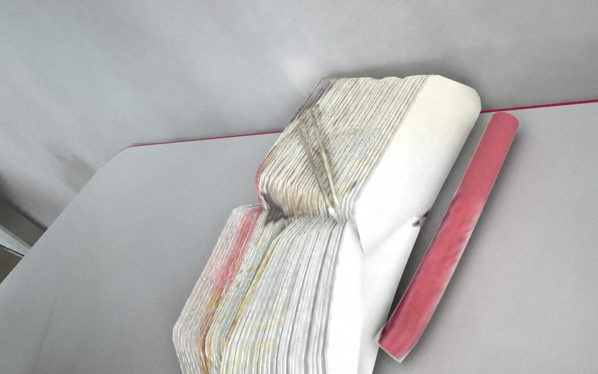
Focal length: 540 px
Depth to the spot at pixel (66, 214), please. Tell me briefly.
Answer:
Close to 475 mm.
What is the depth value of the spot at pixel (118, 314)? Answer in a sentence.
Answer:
I'd say 296 mm.
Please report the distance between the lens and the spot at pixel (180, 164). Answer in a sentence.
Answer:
The depth is 392 mm.
